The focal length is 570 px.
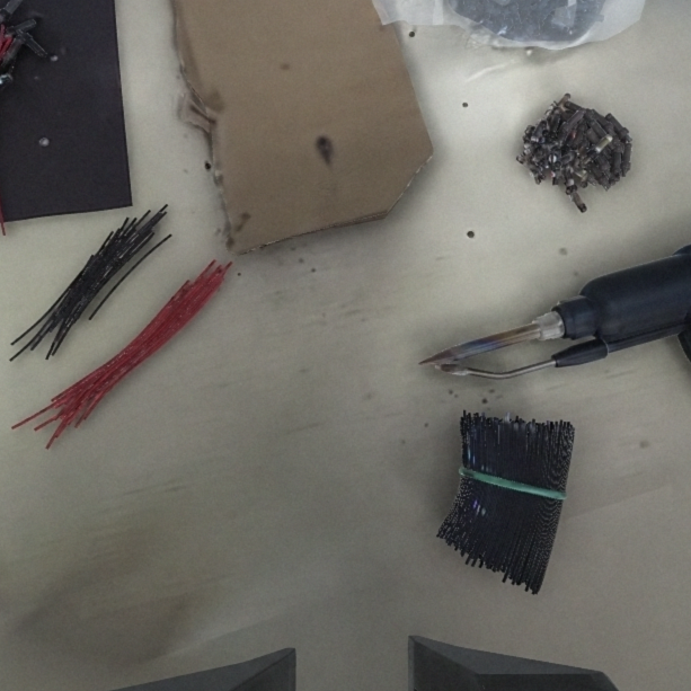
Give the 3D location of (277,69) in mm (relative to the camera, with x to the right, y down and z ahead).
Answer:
(-35, -146, 298)

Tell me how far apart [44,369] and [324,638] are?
0.184 metres

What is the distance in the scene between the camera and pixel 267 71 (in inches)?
11.74

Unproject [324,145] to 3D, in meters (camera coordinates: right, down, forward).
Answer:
(-0.011, -0.102, 0.290)

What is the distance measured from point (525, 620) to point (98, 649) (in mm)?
195

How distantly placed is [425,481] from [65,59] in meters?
0.291

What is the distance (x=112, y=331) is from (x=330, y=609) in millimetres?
169

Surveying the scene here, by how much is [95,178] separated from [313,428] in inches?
6.75

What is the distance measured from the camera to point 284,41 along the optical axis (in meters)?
0.301

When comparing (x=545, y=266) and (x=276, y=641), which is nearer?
(x=276, y=641)

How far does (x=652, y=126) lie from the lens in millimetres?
307

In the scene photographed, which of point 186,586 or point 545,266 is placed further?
point 545,266

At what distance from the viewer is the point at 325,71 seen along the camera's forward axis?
0.979 ft

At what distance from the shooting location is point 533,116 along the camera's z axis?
30.7 cm

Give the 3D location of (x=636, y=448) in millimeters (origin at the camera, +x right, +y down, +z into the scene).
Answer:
(143, 50, 281)

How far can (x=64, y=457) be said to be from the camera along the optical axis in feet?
0.908

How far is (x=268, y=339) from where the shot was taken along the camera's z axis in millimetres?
287

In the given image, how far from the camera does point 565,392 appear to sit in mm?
284

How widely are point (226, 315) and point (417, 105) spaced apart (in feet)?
0.485

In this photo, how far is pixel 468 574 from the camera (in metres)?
0.271
